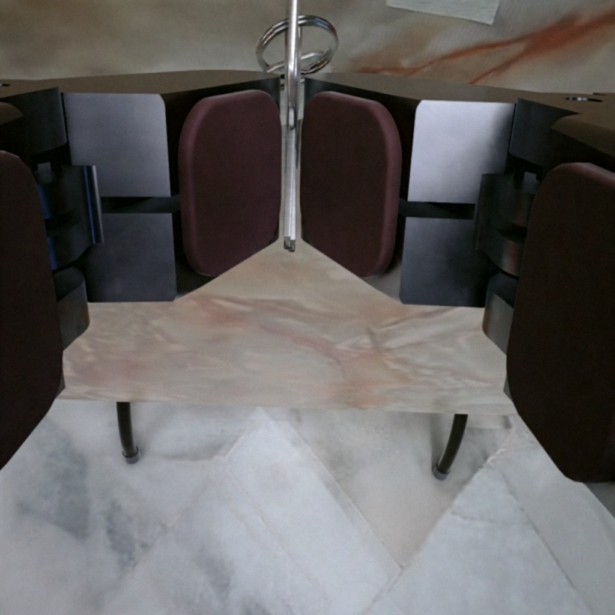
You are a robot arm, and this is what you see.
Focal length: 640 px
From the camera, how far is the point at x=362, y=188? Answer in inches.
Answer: It's roughly 4.2 in from the lens.
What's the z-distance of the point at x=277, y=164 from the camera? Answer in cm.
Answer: That's 12.4 cm.
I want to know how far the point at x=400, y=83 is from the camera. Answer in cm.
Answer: About 11.7 cm from the camera.
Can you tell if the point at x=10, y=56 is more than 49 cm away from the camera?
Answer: Nope.
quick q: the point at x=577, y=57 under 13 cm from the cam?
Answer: Nope.
